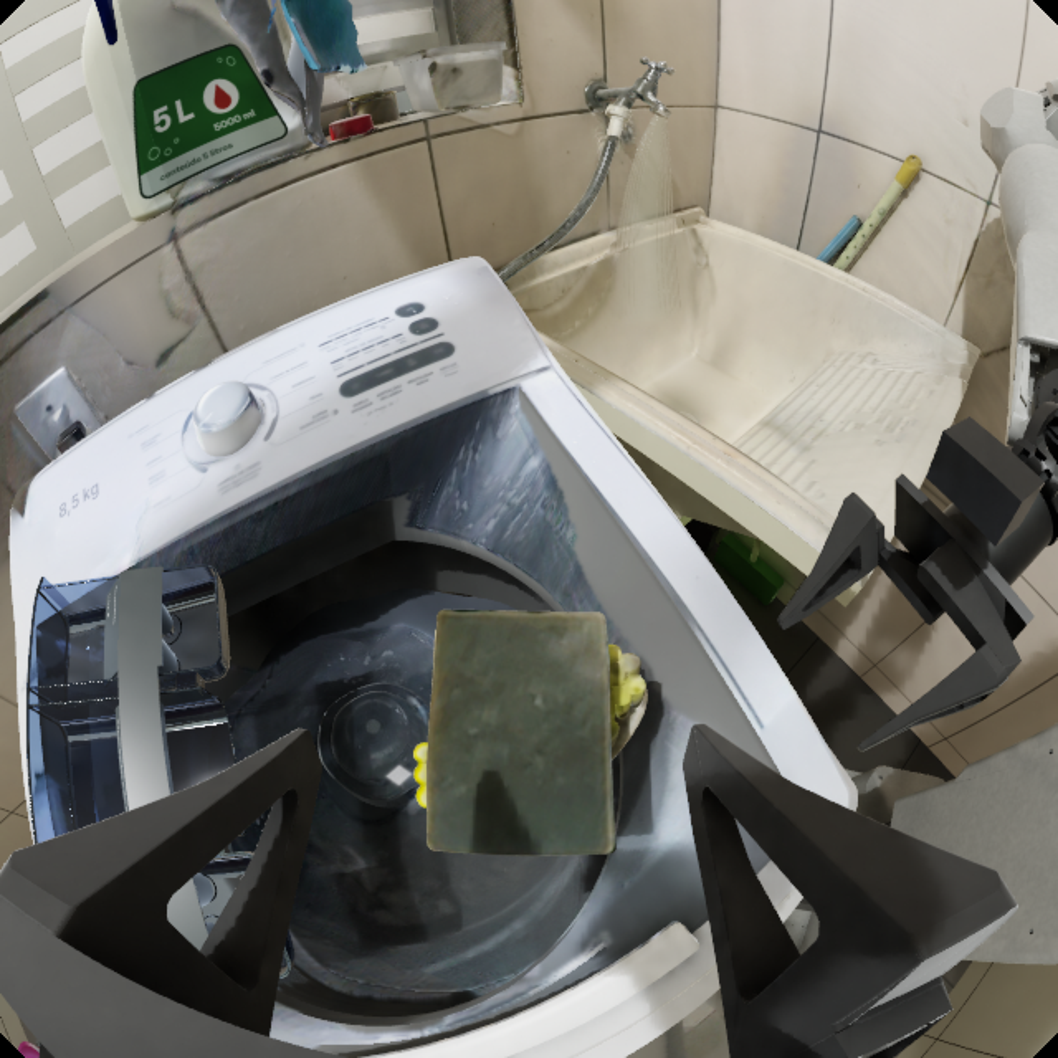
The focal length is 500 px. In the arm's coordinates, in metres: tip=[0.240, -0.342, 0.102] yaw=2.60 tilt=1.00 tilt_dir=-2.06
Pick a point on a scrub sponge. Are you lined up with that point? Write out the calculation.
Scrub sponge: at (534, 710)
Where the gripper would land if lowered vertically: (530, 799)
Error right in the image ≈ 0.002 m
Error up in the image ≈ 0.039 m
Image right, in the arm's axes = (cos(yaw), sin(yaw)) = (cos(2.60), sin(2.60)) = (-0.857, 0.516)
Image up, in the arm's axes = (-sin(yaw), cos(yaw)) = (-0.516, -0.857)
Move = error right × image right + error up × image up = 0.002 × (-0.857, 0.516) + 0.039 × (-0.516, -0.857) = (-0.022, -0.032) m
New position = tip + move = (0.240, -0.342) + (-0.022, -0.032) = (0.218, -0.374) m
Length of the move = √((-0.022)² + (-0.032)²) = 0.039 m
Lined up (within 0.02 m)? 0.039 ≥ 0.02, so no
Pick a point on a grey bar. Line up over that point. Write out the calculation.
Grey bar: at (141, 655)
Where the gripper would land if lowered vertically: (530, 799)
Error right in the image ≈ -0.222 m
Error up in the image ≈ 0.052 m
Image right, in the arm's axes = (cos(yaw), sin(yaw)) = (cos(2.60), sin(2.60)) = (-0.857, 0.516)
Image up, in the arm's axes = (-sin(yaw), cos(yaw)) = (-0.516, -0.857)
Move = error right × image right + error up × image up = -0.222 × (-0.857, 0.516) + 0.052 × (-0.516, -0.857) = (0.163, -0.159) m
New position = tip + move = (0.240, -0.342) + (0.163, -0.159) = (0.403, -0.501) m
Length of the move = √(0.163² + (-0.159)²) = 0.228 m
Lined up already (within 0.02 m)? 0.228 ≥ 0.02, so no
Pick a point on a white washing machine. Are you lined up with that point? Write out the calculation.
White washing machine: at (319, 392)
Where the gripper would land if lowered vertically: (530, 799)
Error right in the image ≈ -0.170 m
Error up in the image ≈ 0.289 m
Image right, in the arm's axes = (cos(yaw), sin(yaw)) = (cos(2.60), sin(2.60)) = (-0.857, 0.516)
Image up, in the arm's axes = (-sin(yaw), cos(yaw)) = (-0.516, -0.857)
Move = error right × image right + error up × image up = -0.170 × (-0.857, 0.516) + 0.289 × (-0.516, -0.857) = (-0.003, -0.335) m
New position = tip + move = (0.240, -0.342) + (-0.003, -0.335) = (0.237, -0.677) m
Length of the move = √((-0.003)² + (-0.335)²) = 0.335 m
Lined up (within 0.02 m)? 0.335 ≥ 0.02, so no
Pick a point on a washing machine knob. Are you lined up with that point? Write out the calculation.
Washing machine knob: at (237, 410)
Where the gripper would land if lowered vertically: (530, 799)
Error right in the image ≈ -0.223 m
Error up in the image ≈ 0.250 m
Image right, in the arm's axes = (cos(yaw), sin(yaw)) = (cos(2.60), sin(2.60)) = (-0.857, 0.516)
Image up, in the arm's axes = (-sin(yaw), cos(yaw)) = (-0.516, -0.857)
Move = error right × image right + error up × image up = -0.223 × (-0.857, 0.516) + 0.250 × (-0.516, -0.857) = (0.062, -0.329) m
New position = tip + move = (0.240, -0.342) + (0.062, -0.329) = (0.302, -0.671) m
Length of the move = √(0.062² + (-0.329)²) = 0.335 m
Lined up (within 0.02 m)? 0.335 ≥ 0.02, so no
